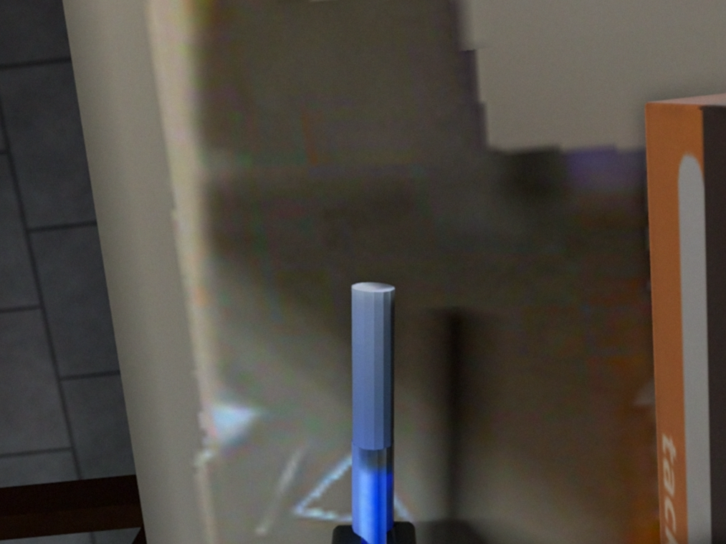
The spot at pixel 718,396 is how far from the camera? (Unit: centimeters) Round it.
Close to 15cm.
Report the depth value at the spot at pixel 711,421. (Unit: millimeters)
It's about 160mm away.
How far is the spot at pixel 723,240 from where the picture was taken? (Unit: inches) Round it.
Somewhere near 6in.
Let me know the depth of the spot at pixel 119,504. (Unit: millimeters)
Roughly 715mm.
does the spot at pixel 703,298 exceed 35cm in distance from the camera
no
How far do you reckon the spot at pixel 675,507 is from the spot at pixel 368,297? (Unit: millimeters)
About 97mm.
